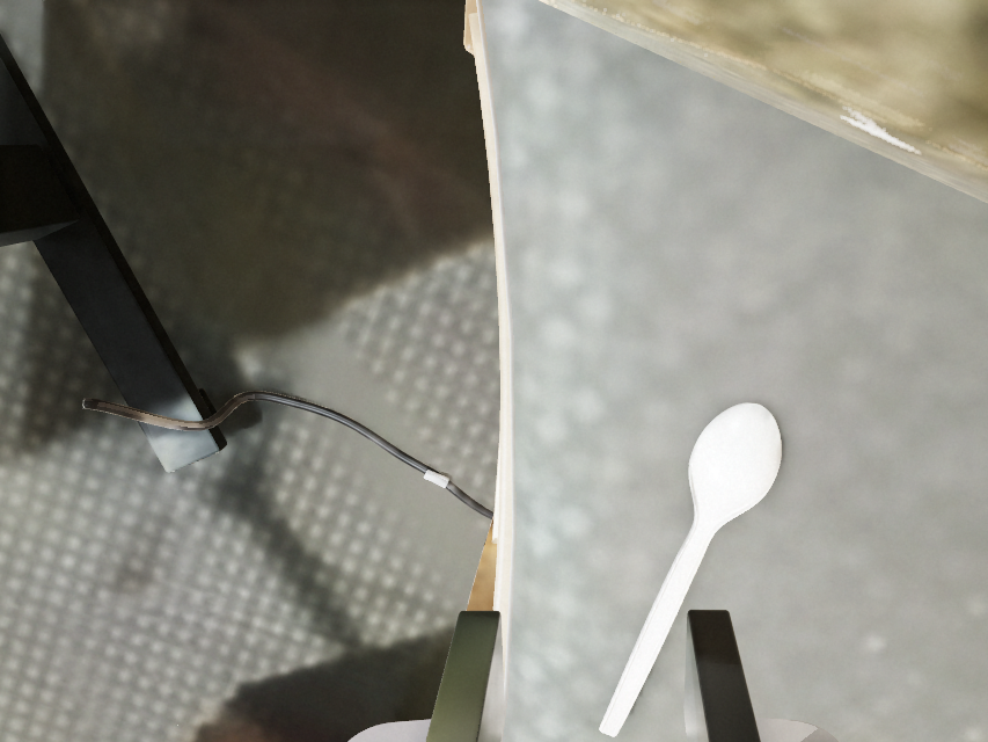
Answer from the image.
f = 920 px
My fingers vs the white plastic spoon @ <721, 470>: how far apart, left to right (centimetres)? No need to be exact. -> Roughly 5 centimetres right.
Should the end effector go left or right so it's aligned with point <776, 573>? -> It's right for point <776, 573>.
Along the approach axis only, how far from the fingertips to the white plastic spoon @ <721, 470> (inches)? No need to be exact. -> 8 inches along the approach axis.
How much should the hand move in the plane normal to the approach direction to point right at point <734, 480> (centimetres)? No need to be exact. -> It's 6 centimetres right and 6 centimetres down.
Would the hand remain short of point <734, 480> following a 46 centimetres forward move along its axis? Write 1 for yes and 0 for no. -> 0
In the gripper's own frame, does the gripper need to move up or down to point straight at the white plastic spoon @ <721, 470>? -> It's down in the gripper's frame.
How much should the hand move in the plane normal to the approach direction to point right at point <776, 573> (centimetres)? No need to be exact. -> Move 8 centimetres right and 10 centimetres down.
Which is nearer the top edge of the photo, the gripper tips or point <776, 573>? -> Point <776, 573> is nearer the top of the photo than the gripper tips.
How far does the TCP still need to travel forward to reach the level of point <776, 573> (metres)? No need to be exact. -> 0.22 metres in the pointing direction.
